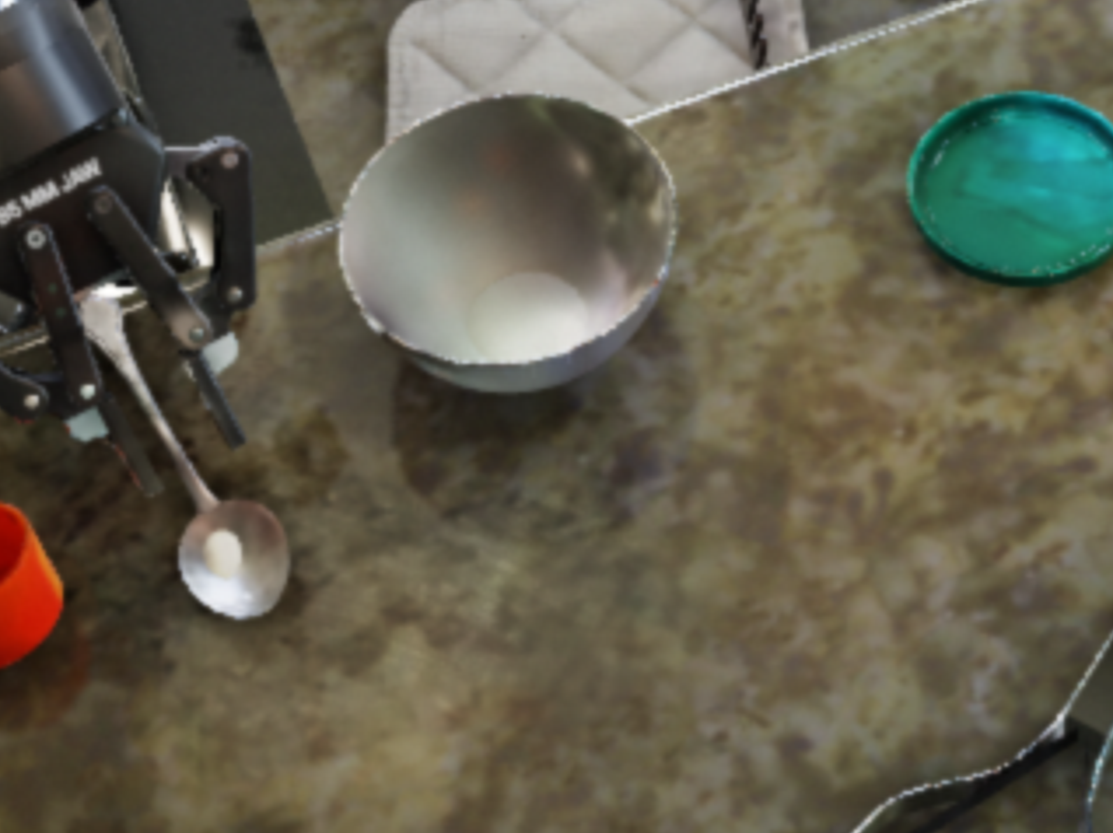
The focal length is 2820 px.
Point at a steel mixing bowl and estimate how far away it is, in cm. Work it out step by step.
Location: (533, 194)
Edges: (340, 243), (675, 243)
Size in pixels = 675 - 340 = 335 px
Actual size ≈ 12.2 cm
Distance from the camera = focal length * actual size / size in pixels = 2820 * 12.2 / 335 = 102.7 cm
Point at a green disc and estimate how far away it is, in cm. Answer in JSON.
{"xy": [1023, 159], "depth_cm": 108.9}
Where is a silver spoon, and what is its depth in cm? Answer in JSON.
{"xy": [246, 600], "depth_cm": 99.1}
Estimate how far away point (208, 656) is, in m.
0.990
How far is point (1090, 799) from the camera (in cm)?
90.6
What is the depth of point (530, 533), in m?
1.009
